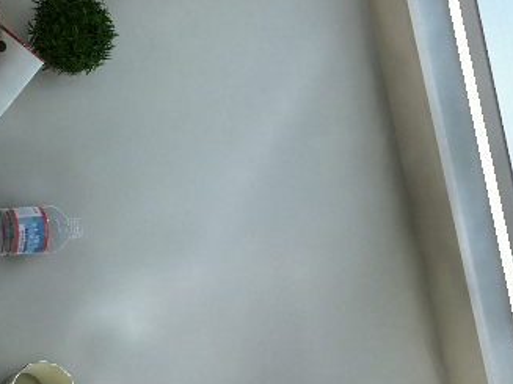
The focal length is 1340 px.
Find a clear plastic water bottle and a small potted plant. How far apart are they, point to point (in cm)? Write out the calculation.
Clear plastic water bottle: pixel (38, 235), depth ~ 178.6 cm
Small potted plant: pixel (80, 25), depth ~ 179.0 cm
Gap across the image ~ 28.7 cm
Depth gap = 179.0 - 178.6 = 0.4 cm
Straight-line distance = sqrt(gap across the image**2 + depth gap**2) = sqrt(28.7**2 + 0.4**2) = 28.7 cm
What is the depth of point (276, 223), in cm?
200.8
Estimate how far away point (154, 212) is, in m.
1.926
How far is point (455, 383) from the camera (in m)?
2.091
